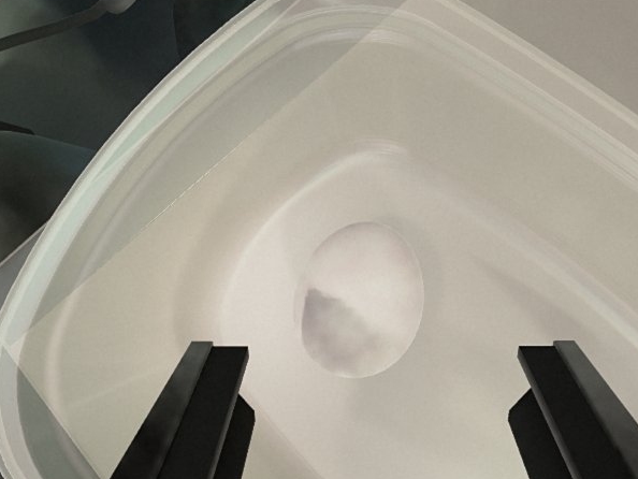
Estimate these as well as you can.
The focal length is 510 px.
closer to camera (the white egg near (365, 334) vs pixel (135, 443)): pixel (135, 443)
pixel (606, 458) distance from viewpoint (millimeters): 78
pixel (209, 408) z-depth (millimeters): 92
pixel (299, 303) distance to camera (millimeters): 158
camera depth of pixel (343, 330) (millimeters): 147
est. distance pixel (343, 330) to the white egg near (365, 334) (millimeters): 7
